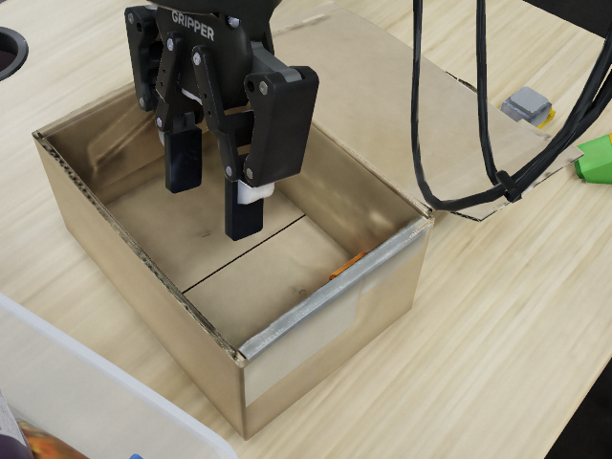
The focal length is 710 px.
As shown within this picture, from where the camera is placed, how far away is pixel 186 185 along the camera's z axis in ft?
1.415

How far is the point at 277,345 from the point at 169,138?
13.4cm

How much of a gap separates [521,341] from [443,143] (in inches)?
6.17

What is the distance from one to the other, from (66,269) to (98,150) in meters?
0.097

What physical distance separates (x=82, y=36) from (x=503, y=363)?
518 mm

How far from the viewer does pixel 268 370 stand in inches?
16.26

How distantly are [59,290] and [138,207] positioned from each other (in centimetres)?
9.3

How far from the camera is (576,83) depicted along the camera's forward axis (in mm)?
699

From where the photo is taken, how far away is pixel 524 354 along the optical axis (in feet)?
1.683

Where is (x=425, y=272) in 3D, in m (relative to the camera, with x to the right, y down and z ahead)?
(0.094, 0.033, 0.555)

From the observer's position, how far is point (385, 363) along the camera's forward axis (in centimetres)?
50.5

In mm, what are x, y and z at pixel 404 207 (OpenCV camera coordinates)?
(65, -15, 465)

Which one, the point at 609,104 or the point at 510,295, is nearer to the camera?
the point at 510,295

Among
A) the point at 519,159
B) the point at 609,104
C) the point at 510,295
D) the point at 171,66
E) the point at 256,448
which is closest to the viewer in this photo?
the point at 171,66

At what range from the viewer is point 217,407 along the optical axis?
1.557 feet

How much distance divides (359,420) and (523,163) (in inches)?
8.38

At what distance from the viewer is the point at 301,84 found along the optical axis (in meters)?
0.319

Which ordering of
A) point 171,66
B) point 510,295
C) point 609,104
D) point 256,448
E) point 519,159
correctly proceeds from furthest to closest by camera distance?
point 609,104 > point 510,295 > point 519,159 > point 256,448 > point 171,66

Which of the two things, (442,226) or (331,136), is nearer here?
(331,136)

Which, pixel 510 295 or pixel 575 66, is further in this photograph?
pixel 575 66

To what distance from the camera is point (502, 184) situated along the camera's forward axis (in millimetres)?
239

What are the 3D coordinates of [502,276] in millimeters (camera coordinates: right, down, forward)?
(154, 37, 554)

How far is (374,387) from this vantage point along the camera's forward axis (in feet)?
1.618
